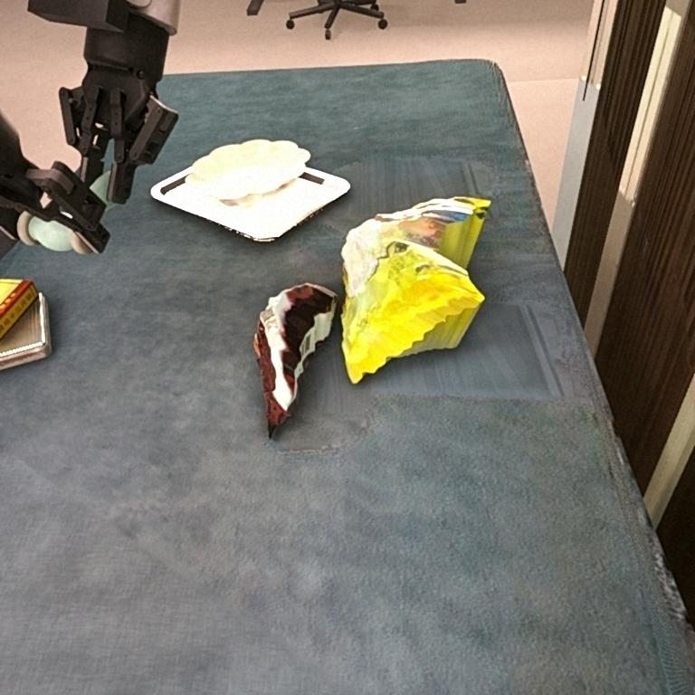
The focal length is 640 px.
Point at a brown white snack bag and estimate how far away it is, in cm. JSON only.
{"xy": [280, 343], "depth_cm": 60.9}
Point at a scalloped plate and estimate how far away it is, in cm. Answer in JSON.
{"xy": [233, 162], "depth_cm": 97.9}
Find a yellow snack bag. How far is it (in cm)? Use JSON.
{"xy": [397, 280], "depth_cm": 63.2}
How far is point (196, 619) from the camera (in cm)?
45.8
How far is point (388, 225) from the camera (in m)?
0.674
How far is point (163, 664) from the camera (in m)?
0.435
